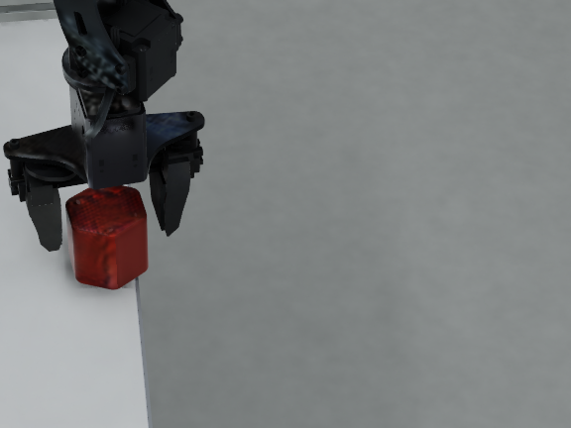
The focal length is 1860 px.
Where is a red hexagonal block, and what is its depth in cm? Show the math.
Location: (91, 219)
Edge pixels: (68, 241), (147, 235)
Span in pixels = sqrt((147 - 68)**2 + (241 - 235)**2) = 79 px
Actual span ~ 4.2 cm
Depth = focal length * actual span / span in pixels = 1860 * 4.2 / 79 = 98.9 cm
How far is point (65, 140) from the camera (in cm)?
93.0
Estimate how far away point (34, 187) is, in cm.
92.8
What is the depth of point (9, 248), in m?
1.005
